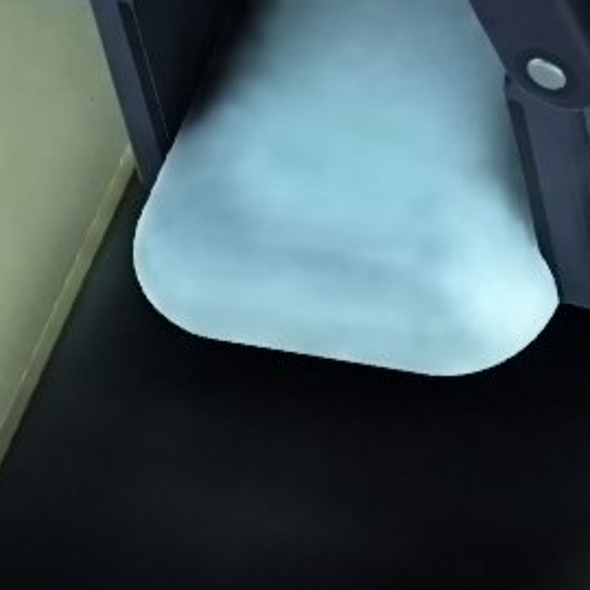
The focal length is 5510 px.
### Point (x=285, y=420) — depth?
Around 0.595 meters.

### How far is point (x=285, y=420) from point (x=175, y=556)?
Straight line: 0.019 meters.

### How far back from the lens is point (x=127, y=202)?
0.611 meters or so.

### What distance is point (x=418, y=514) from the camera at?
About 0.586 meters from the camera.

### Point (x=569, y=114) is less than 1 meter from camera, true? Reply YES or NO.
YES.

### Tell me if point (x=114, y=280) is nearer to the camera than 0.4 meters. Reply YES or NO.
NO.

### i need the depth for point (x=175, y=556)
Approximately 0.591 meters.

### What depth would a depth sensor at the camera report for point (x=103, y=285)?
Around 0.607 meters.

